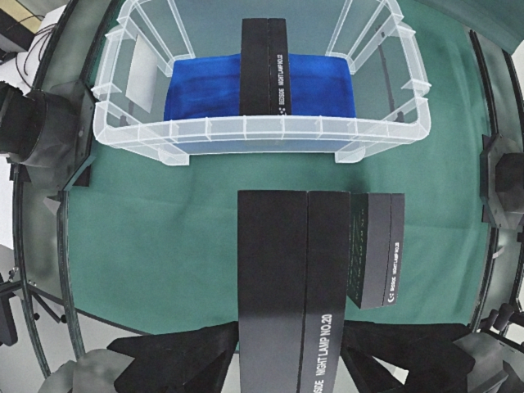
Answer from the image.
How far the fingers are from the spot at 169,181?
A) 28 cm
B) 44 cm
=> A
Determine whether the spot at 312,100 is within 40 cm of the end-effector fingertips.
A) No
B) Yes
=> B
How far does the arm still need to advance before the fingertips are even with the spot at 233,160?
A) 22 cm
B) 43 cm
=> A
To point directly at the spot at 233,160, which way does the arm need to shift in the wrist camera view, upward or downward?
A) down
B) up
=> B
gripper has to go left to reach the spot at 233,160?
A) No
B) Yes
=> B
